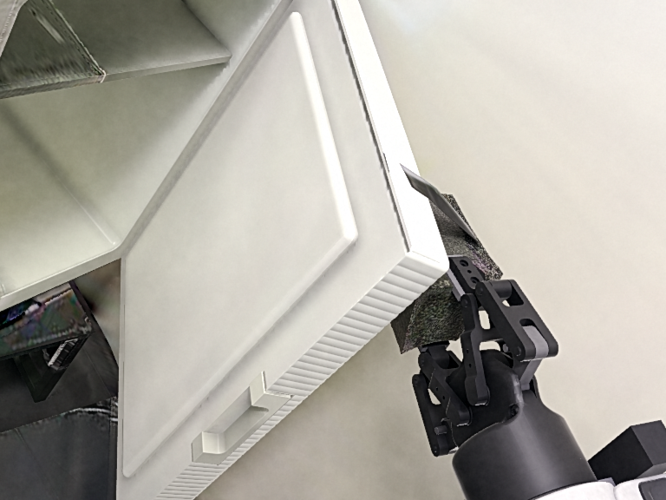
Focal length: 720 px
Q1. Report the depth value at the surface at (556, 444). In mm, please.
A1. 405 mm

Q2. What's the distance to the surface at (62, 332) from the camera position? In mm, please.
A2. 810 mm

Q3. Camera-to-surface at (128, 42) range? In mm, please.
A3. 588 mm

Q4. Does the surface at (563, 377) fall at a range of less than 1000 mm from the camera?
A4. Yes

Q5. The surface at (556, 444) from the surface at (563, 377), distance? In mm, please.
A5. 198 mm

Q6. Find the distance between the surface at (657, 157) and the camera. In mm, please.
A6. 520 mm

